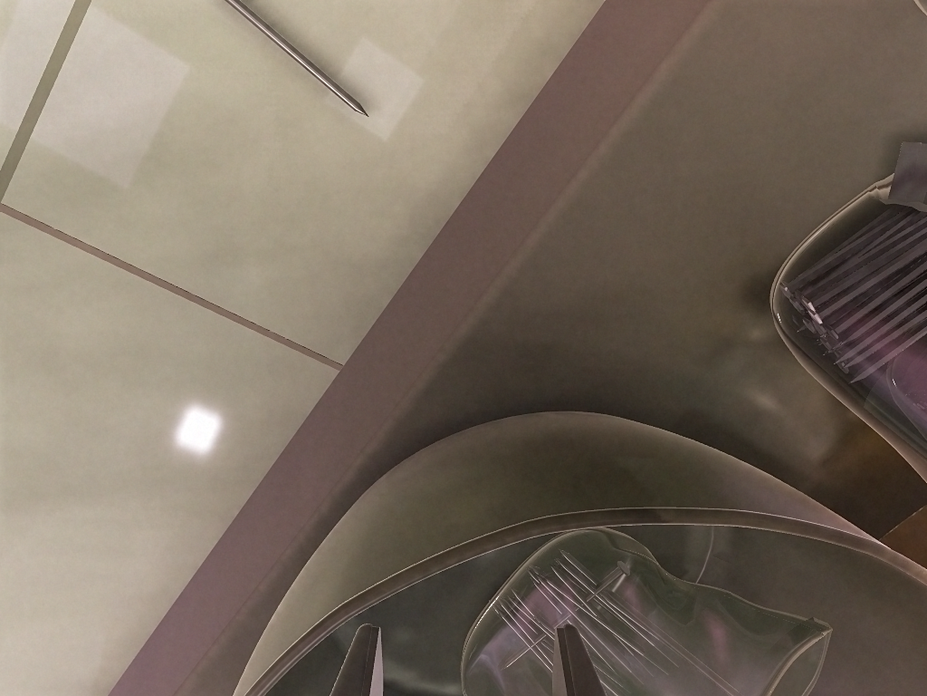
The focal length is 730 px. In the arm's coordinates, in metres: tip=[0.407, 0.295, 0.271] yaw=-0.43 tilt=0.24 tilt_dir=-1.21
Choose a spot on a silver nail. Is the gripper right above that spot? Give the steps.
Silver nail: pixel (347, 100)
Going straight down, the gripper lands at: (371, 179)
Error right in the picture ≈ -0.007 m
Error up in the picture ≈ 0.031 m
Picture right, in the arm's axes = (cos(yaw), sin(yaw)) = (cos(-0.43), sin(-0.43)) = (0.909, -0.417)
Picture up, in the arm's axes = (-sin(yaw), cos(yaw)) = (0.417, 0.909)
Move = error right × picture right + error up × picture up = -0.007 × (0.909, -0.417) + 0.031 × (0.417, 0.909) = (0.007, 0.031) m
New position = tip + move = (0.407, 0.295) + (0.007, 0.031) = (0.414, 0.326) m
Length of the move = √(0.007² + 0.031²) = 0.032 m
Lined up (within 0.02 m)? 0.032 ≥ 0.02, so no
